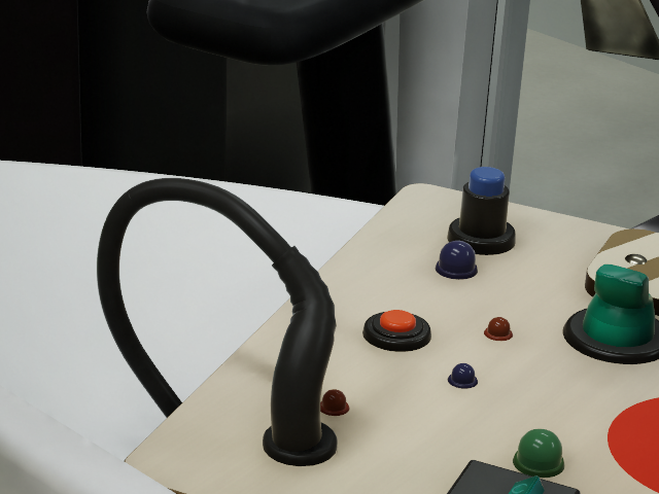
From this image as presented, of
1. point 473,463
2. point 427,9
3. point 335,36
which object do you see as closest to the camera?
point 473,463

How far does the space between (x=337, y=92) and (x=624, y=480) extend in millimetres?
612

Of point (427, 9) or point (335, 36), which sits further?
point (427, 9)

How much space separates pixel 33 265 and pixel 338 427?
5.64 inches

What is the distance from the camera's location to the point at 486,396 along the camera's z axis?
0.350 meters

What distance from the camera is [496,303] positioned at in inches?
15.18

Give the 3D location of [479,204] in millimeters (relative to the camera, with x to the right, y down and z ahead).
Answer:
(35, -10, 404)

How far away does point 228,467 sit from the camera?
323mm

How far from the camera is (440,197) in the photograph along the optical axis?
0.434m

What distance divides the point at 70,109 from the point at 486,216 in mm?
1180

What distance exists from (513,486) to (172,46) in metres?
1.240

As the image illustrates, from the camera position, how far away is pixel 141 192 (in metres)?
0.340

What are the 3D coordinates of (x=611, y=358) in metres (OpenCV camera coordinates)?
(0.059, 0.023, 0.364)

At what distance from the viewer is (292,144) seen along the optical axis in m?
1.576

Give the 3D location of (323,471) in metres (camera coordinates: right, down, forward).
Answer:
(-0.001, 0.042, 0.323)

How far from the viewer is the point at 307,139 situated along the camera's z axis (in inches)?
37.21

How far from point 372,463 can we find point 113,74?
130.6 cm

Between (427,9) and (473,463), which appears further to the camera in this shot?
(427,9)

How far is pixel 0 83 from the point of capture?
1.482 meters

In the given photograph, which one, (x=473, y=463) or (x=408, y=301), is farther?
(x=408, y=301)

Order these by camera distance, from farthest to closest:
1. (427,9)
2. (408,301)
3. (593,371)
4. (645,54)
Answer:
(427,9) > (645,54) > (408,301) > (593,371)

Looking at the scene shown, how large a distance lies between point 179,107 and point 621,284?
1.204 metres

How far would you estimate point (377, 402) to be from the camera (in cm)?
34.6
